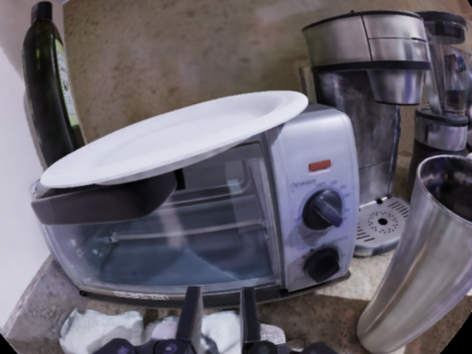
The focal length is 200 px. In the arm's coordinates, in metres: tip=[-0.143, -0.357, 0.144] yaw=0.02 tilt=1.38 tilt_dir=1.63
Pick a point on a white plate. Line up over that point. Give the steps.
White plate: pixel (217, 127)
Going straight down, the gripper lands at: (246, 343)
Error right in the picture ≈ 0.011 m (measured parallel to the ground, though from here the point appears left of the landing spot)
Error up in the picture ≈ 0.103 m
Picture right, in the arm's axes = (cos(yaw), sin(yaw)) = (cos(0.02), sin(0.02)) = (1.000, 0.020)
Picture up, in the arm's axes = (-sin(yaw), cos(yaw)) = (-0.020, 1.000)
Move = error right × picture right + error up × picture up = 0.011 × (1.000, 0.020) + 0.103 × (-0.020, 1.000) = (0.009, 0.103) m
Target = tip + move = (-0.143, -0.357) + (0.009, 0.103) = (-0.134, -0.254) m
Length of the move = √(0.009² + 0.103²) = 0.103 m
Lined up before the move (within 0.02 m)? 0.103 ≥ 0.02, so no
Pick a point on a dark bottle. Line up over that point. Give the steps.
Dark bottle: pixel (42, 80)
Going straight down, the gripper lands at: (246, 343)
Error right in the picture ≈ -0.197 m
Error up in the picture ≈ 0.122 m
Picture right, in the arm's axes = (cos(yaw), sin(yaw)) = (cos(0.02), sin(0.02)) = (1.000, 0.020)
Picture up, in the arm's axes = (-sin(yaw), cos(yaw)) = (-0.020, 1.000)
Move = error right × picture right + error up × picture up = -0.197 × (1.000, 0.020) + 0.122 × (-0.020, 1.000) = (-0.199, 0.118) m
Target = tip + move = (-0.143, -0.357) + (-0.199, 0.118) = (-0.342, -0.239) m
Length of the move = √((-0.199)² + 0.118²) = 0.231 m
Lined up before the move (within 0.02 m)? 0.231 ≥ 0.02, so no
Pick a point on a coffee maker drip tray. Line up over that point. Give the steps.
Coffee maker drip tray: pixel (379, 208)
Going straight down, the gripper lands at: (246, 343)
Error right in the picture ≈ 0.248 m
Error up in the picture ≈ 0.160 m
Picture right, in the arm's axes = (cos(yaw), sin(yaw)) = (cos(0.02), sin(0.02)) = (1.000, 0.020)
Picture up, in the arm's axes = (-sin(yaw), cos(yaw)) = (-0.020, 1.000)
Move = error right × picture right + error up × picture up = 0.248 × (1.000, 0.020) + 0.160 × (-0.020, 1.000) = (0.245, 0.165) m
Target = tip + move = (-0.143, -0.357) + (0.245, 0.165) = (0.102, -0.192) m
Length of the move = √(0.245² + 0.165²) = 0.295 m
Lined up before the move (within 0.02 m)? 0.295 ≥ 0.02, so no
